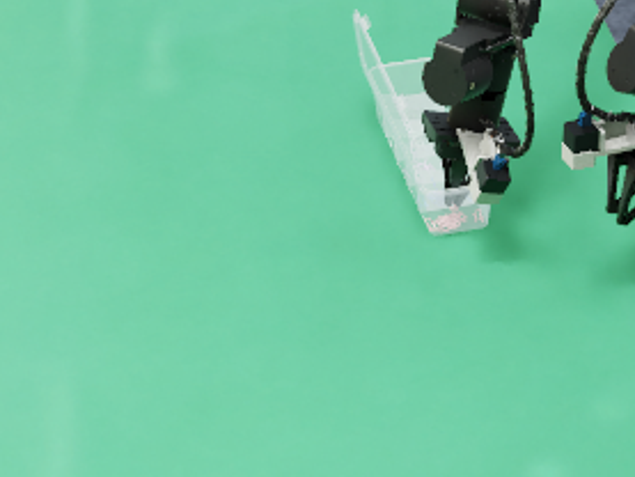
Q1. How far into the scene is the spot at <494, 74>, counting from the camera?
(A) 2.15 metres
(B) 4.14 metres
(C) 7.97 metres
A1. (B) 4.14 metres

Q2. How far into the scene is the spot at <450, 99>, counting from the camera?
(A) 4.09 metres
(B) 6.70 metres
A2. (A) 4.09 metres

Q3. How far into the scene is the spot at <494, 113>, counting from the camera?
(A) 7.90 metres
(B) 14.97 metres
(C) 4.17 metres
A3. (C) 4.17 metres

